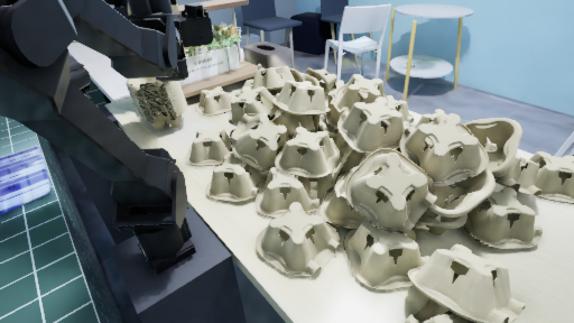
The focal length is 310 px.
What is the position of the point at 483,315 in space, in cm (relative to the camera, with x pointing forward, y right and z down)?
(32.4, 20.2, 15.8)

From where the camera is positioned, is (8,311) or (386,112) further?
(8,311)

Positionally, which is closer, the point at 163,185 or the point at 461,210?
the point at 163,185

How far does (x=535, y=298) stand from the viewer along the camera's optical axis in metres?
0.40

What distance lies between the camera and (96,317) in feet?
2.41

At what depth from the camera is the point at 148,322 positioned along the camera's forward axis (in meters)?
0.42

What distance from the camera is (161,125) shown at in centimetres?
80.1

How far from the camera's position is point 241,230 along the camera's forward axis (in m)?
0.51

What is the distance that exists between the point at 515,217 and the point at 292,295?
375 millimetres

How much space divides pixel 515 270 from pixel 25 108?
0.57 meters

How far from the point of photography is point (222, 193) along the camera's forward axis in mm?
577

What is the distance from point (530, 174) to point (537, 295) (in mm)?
202

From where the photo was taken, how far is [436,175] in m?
0.45

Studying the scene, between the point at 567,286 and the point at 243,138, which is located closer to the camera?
the point at 567,286

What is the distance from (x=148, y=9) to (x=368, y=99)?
39.3 centimetres

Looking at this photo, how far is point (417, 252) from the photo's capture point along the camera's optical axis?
413 millimetres

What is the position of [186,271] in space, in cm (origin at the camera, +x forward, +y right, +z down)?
(45.3, -14.4, 15.9)

